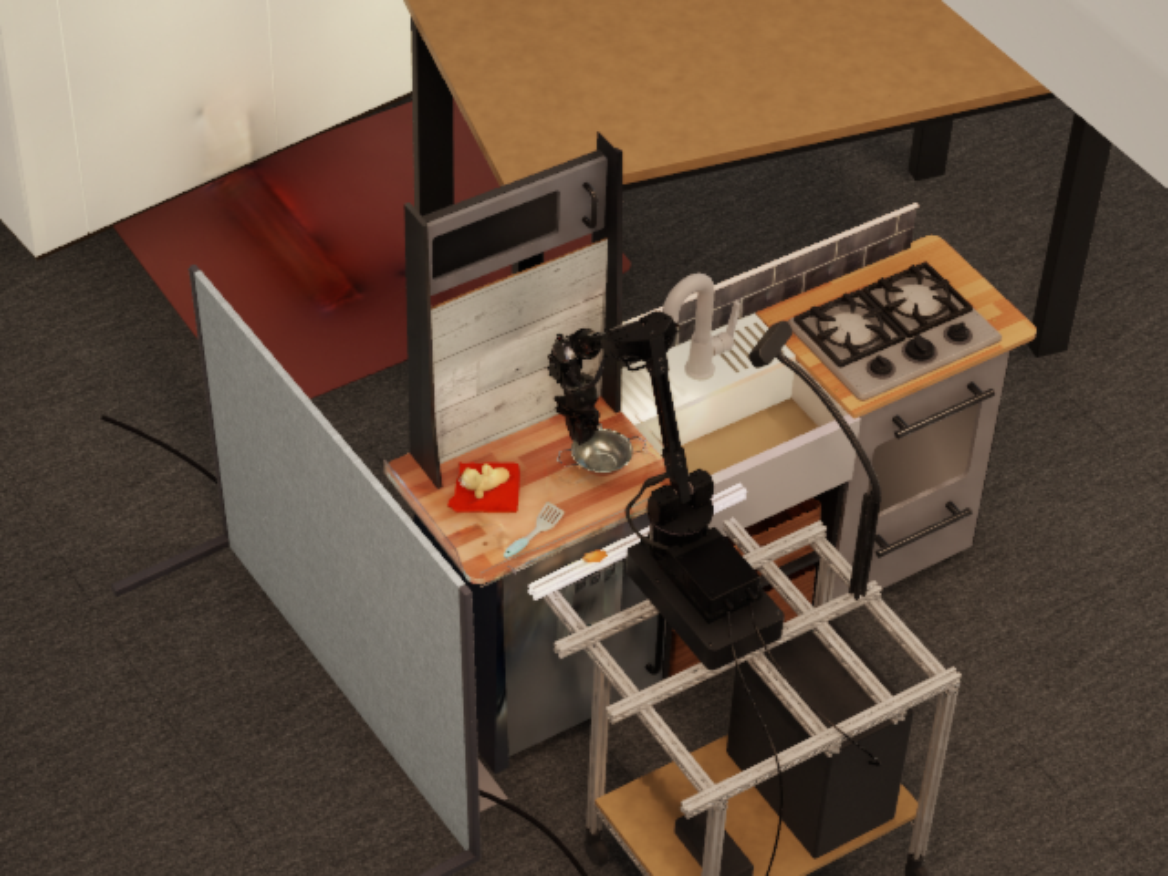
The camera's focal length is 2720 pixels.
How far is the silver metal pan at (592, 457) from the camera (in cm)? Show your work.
Real span ≈ 10.1 cm
Edges: (573, 464), (631, 442)
Span in pixels = √((631 - 573)² + (464 - 442)²) = 62 px
Depth = focal length × real span / span in pixels = 2720 × 10.1 / 62 = 443.1 cm
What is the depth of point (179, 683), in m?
4.604
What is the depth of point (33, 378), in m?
5.106
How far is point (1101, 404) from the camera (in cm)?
514.2
